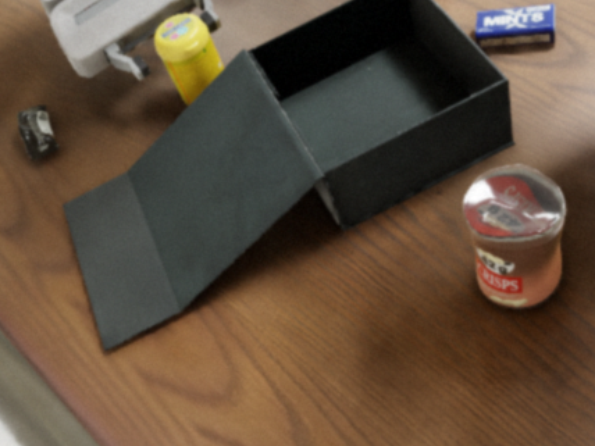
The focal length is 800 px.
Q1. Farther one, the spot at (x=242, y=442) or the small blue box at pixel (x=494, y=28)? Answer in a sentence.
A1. Of the spot at (x=242, y=442) and the small blue box at pixel (x=494, y=28), the more distant from the viewpoint is the small blue box at pixel (x=494, y=28).

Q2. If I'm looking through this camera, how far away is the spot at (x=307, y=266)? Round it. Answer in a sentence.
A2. The z-distance from the camera to the spot at (x=307, y=266) is 72 centimetres.

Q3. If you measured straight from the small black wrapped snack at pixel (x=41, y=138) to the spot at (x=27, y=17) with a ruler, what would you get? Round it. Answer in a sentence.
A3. A string stretched from the small black wrapped snack at pixel (x=41, y=138) to the spot at (x=27, y=17) would measure 28 centimetres.

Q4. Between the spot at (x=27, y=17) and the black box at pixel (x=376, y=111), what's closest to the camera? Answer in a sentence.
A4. Between the spot at (x=27, y=17) and the black box at pixel (x=376, y=111), the one more in the foreground is the black box at pixel (x=376, y=111).

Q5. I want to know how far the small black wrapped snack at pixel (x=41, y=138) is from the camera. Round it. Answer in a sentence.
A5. Judging by eye, the small black wrapped snack at pixel (x=41, y=138) is 91 centimetres from the camera.

